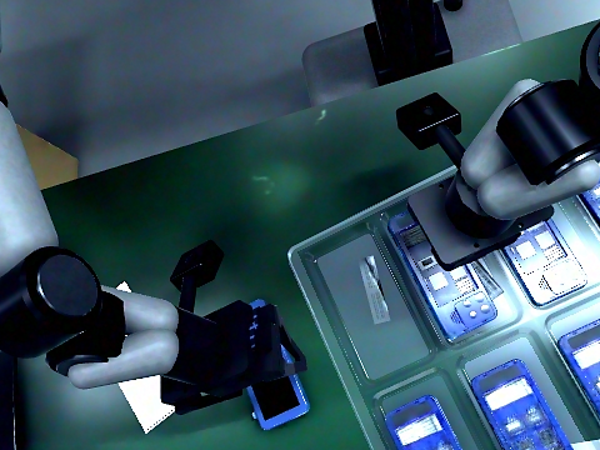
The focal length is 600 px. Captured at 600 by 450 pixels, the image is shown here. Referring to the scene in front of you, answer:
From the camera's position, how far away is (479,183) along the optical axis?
43.6cm

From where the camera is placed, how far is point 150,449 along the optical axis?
2.151ft

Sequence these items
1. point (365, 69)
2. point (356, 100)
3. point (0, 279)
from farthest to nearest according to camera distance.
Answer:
point (365, 69) → point (356, 100) → point (0, 279)

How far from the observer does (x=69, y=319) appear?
0.394 meters

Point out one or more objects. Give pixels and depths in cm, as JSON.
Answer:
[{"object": "blue phone", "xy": [513, 415], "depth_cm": 56.5}]

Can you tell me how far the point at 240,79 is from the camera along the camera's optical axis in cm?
163.2

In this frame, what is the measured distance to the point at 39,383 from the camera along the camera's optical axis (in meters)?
0.710

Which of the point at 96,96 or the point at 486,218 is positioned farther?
the point at 96,96

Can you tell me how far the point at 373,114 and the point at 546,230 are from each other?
225 millimetres

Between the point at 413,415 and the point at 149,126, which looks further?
the point at 149,126

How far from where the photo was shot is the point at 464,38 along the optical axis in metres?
1.289

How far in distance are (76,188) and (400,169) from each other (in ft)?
1.349

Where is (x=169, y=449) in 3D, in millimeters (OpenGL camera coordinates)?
(-143, -245, -650)

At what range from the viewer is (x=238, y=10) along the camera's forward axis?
1.689 metres

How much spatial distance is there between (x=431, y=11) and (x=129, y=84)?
0.975 meters

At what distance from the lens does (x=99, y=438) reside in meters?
0.674

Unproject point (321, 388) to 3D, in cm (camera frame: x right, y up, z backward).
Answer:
(2.3, -17.0, -62.5)

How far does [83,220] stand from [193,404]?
31.7 centimetres
